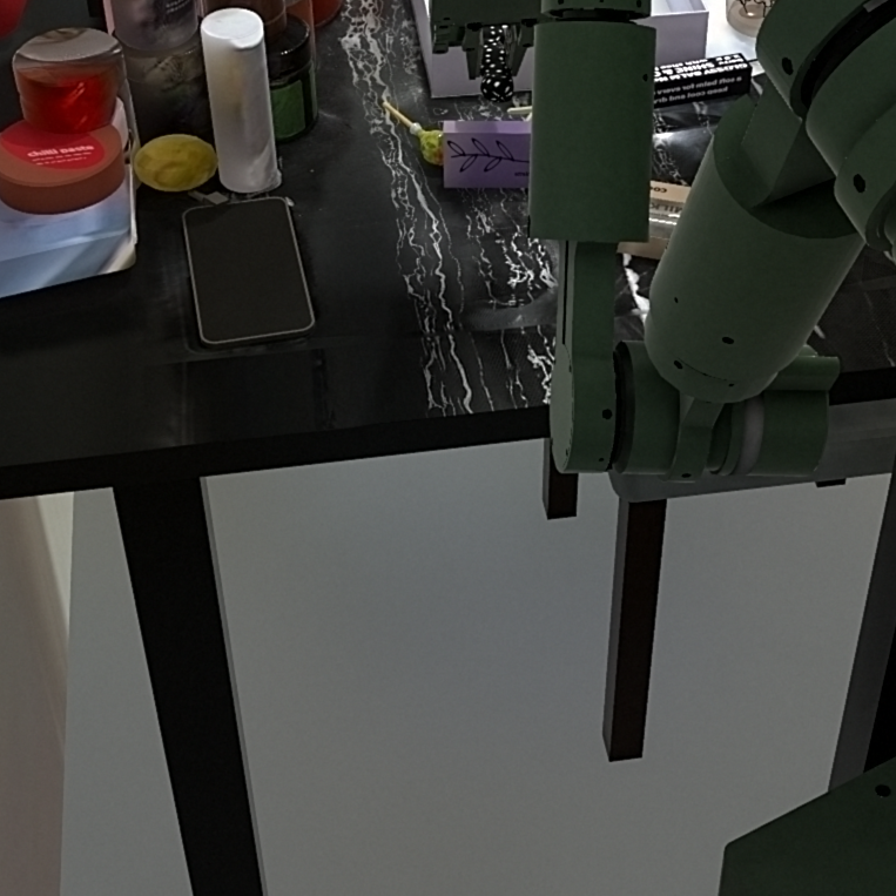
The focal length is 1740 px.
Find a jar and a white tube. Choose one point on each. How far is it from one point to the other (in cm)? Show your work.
Jar: at (160, 9), depth: about 127.1 cm
White tube: at (251, 162), depth: about 129.7 cm
Difference across the image: about 12.6 cm
Depth difference = 129.7 - 127.1 = 2.6 cm
Total distance = sqrt(difference across the image^2 + depth difference^2) = sqrt(12.6^2 + 2.6^2) = 12.9 cm
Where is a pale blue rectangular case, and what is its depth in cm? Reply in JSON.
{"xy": [45, 257], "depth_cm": 119.4}
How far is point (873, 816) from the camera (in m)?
1.378
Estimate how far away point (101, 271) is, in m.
1.217
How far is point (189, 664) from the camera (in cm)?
132.7
